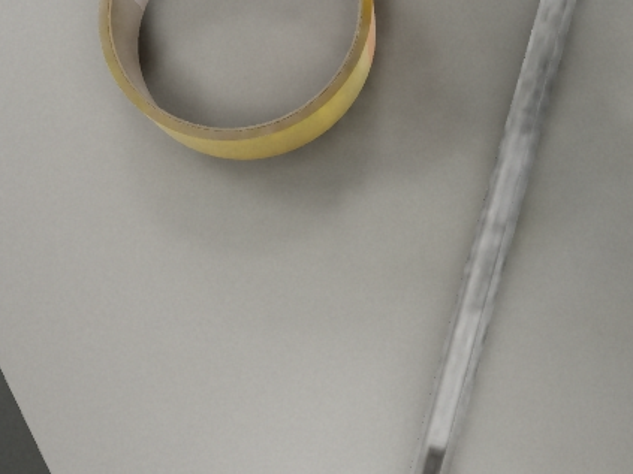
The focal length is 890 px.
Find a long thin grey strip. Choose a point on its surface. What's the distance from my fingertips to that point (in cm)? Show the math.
Where the fingertips would meet: at (317, 390), depth ≈ 11.2 cm
Long thin grey strip: at (428, 444), depth ≈ 28.3 cm
Ahead = object depth - fingertip depth = 28.3 - 11.2 = 17.1 cm
Right of the fingertips ≈ 2.7 cm
Down from the fingertips ≈ 5.6 cm
Distance = √(ahead² + right² + down²) = √(17.1² + 2.7² + 5.6²) = 18.2 cm
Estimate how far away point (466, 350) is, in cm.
28.7
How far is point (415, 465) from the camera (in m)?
0.286
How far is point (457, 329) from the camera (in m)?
0.289
